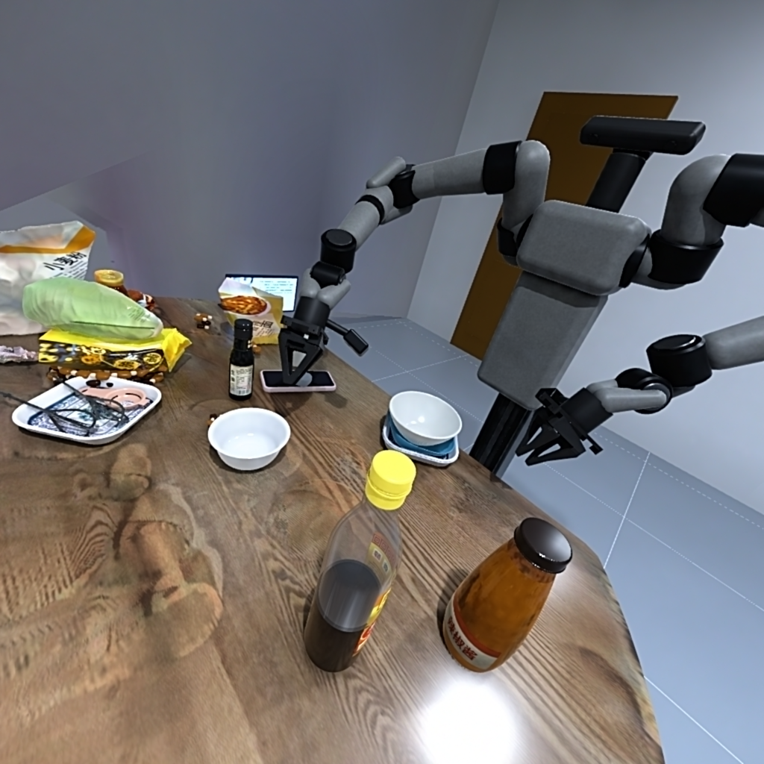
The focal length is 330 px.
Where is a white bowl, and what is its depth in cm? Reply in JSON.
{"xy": [234, 433], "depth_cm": 55.3}
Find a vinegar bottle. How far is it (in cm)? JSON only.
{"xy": [353, 558], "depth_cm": 24.9}
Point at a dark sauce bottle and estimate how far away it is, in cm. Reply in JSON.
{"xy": [237, 381], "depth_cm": 62.7}
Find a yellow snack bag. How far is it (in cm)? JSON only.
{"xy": [100, 352], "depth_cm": 57.9}
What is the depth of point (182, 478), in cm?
47.6
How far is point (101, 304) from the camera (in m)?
0.561
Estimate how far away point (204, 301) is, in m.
1.026
